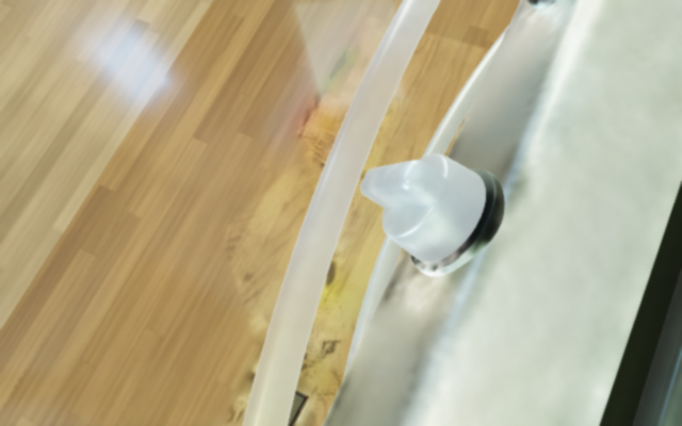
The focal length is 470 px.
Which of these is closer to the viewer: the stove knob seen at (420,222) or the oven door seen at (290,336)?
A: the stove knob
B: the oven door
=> A
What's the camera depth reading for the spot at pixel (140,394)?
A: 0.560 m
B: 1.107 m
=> B
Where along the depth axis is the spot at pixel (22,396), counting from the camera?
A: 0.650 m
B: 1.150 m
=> B
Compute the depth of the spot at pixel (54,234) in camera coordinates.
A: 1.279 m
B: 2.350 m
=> A
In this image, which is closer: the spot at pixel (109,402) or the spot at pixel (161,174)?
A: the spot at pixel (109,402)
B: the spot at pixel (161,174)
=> A
